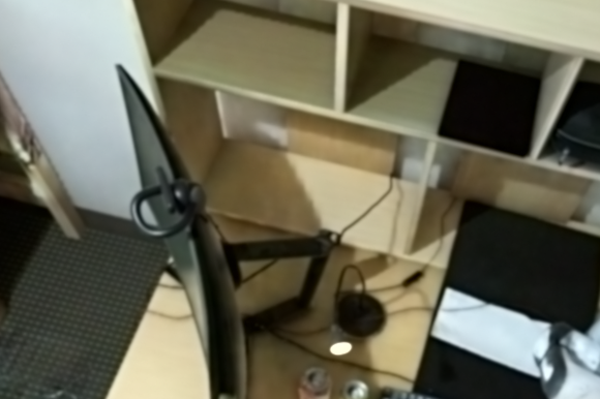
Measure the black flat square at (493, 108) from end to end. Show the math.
Physical size ≈ 18.1 cm
Edges: (447, 97), (534, 119)
Apparent size = √((534 - 447)² + (119 - 97)²) = 90 px
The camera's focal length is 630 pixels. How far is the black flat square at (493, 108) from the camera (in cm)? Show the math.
Depth = focal length × physical size / apparent size = 630 × 18.1 / 90 = 126.7 cm
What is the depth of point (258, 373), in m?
1.489
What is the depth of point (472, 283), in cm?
163.2
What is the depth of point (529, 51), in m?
1.308
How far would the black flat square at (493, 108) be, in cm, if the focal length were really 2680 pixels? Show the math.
Depth = focal length × physical size / apparent size = 2680 × 18.1 / 90 = 539.0 cm
